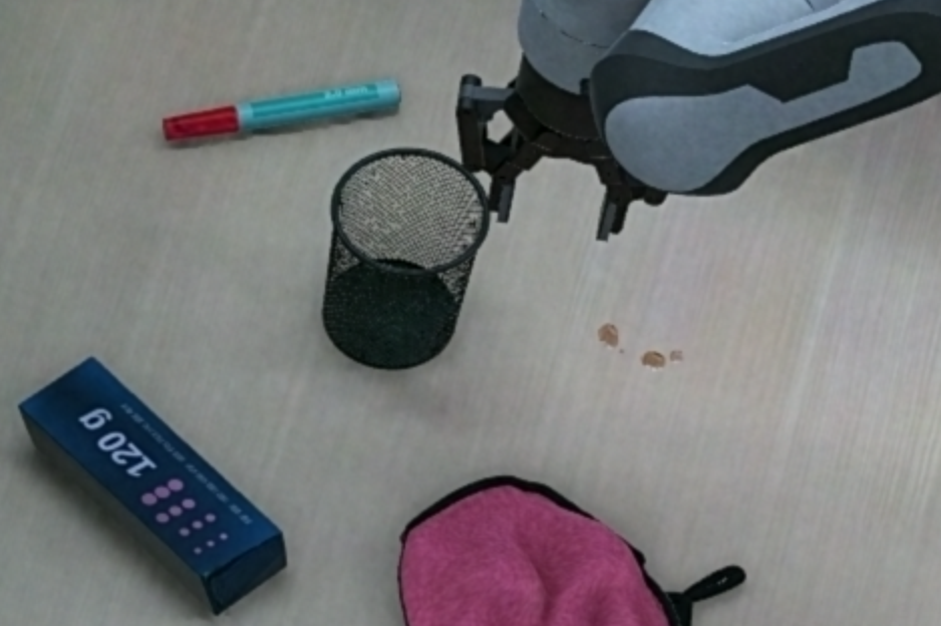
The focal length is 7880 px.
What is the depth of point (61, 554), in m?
4.532
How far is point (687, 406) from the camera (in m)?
4.642
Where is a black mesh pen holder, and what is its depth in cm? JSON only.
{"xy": [396, 311], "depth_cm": 465.5}
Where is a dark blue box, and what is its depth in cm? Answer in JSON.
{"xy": [95, 442], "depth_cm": 453.7}
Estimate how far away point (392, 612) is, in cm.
453.5
